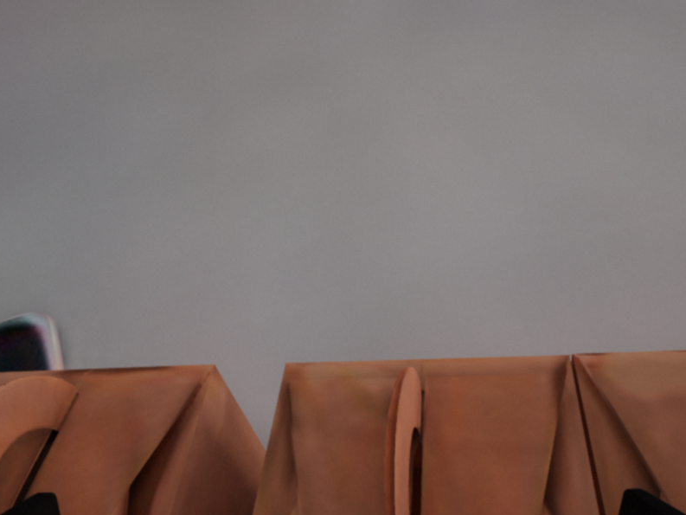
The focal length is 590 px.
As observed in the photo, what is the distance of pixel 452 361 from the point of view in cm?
19.4

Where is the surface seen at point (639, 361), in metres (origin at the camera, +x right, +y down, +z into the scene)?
(0.092, 0.032, 0.178)

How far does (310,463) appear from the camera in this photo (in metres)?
0.175

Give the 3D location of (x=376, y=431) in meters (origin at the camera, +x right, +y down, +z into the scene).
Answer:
(0.010, 0.053, 0.178)

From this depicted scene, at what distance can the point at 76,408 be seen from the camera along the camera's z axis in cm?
20.8

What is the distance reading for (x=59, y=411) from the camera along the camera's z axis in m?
0.204

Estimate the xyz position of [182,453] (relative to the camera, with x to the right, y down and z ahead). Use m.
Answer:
(-0.052, 0.064, 0.192)

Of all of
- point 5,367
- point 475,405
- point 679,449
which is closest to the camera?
point 679,449

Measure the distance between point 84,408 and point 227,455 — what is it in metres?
0.053

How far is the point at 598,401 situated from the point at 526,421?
0.025 meters

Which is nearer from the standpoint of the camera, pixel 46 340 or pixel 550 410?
pixel 550 410

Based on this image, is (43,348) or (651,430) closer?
(651,430)

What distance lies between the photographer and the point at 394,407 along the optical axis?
153 millimetres

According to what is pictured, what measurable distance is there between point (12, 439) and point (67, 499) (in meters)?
0.025

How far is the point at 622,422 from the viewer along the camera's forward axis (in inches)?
6.47

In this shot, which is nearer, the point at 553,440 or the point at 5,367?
the point at 553,440

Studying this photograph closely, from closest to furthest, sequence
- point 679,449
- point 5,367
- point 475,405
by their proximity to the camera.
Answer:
1. point 679,449
2. point 475,405
3. point 5,367

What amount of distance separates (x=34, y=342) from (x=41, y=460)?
16.2 cm

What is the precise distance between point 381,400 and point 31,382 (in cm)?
11.4

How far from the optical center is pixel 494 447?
0.166 m

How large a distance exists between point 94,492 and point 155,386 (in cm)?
4.0

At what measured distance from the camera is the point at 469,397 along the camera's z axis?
0.593 feet

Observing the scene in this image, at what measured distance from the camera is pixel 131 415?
202 millimetres
